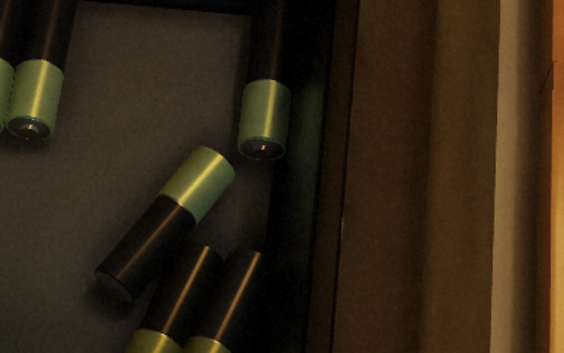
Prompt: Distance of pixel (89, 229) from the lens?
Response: roughly 39.2 centimetres

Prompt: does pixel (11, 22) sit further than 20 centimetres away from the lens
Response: yes

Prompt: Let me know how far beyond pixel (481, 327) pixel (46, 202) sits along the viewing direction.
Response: roughly 12.2 centimetres

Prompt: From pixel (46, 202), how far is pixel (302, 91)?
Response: roughly 8.0 centimetres

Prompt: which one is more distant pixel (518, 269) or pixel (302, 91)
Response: pixel (302, 91)

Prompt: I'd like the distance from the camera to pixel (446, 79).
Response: roughly 38.9 centimetres

